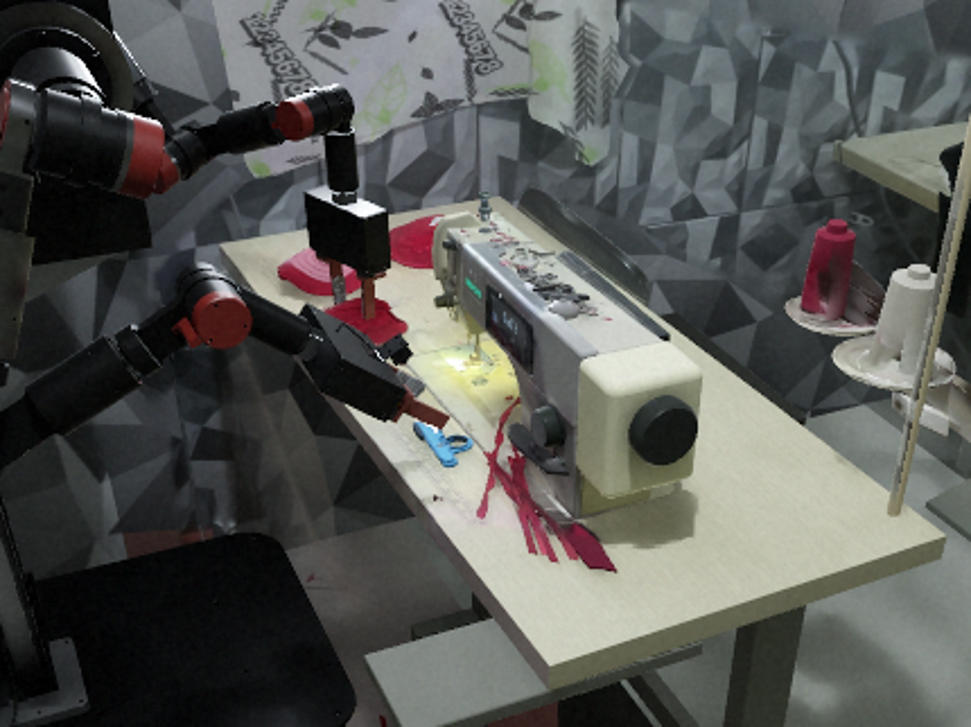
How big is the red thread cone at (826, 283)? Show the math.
Real span ≈ 12.7 cm
Opposite edges: (819, 320), (840, 219)
Span in the image = √((840 − 819)² + (320 − 219)²) = 103 px
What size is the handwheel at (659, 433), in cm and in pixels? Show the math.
Real span ≈ 7.6 cm
Opposite edges: (638, 455), (688, 405)
Span in the image = √((688 − 638)² + (455 − 405)²) = 71 px
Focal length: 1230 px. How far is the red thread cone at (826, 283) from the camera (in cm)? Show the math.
Depth = focal length × real span ÷ span in the image = 1230 × 12.7 ÷ 103 = 151.7 cm
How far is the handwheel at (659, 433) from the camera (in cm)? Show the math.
Depth = focal length × real span ÷ span in the image = 1230 × 7.6 ÷ 71 = 131.7 cm
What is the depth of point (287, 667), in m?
1.938
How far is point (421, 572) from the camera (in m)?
2.651
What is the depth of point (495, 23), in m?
2.254
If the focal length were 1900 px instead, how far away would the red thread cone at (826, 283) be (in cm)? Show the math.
Depth = focal length × real span ÷ span in the image = 1900 × 12.7 ÷ 103 = 234.3 cm
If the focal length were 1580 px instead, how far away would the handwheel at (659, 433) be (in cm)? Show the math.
Depth = focal length × real span ÷ span in the image = 1580 × 7.6 ÷ 71 = 169.1 cm
